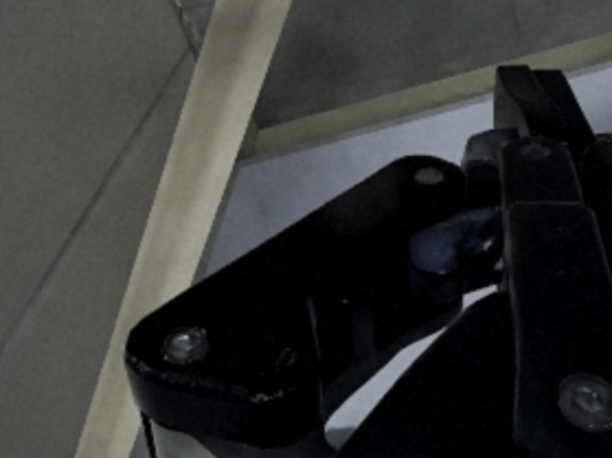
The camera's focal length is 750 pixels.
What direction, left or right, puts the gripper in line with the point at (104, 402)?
left
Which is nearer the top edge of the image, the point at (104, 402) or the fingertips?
the fingertips
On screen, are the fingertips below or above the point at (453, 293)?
above
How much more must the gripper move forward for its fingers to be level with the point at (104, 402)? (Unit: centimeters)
2.5
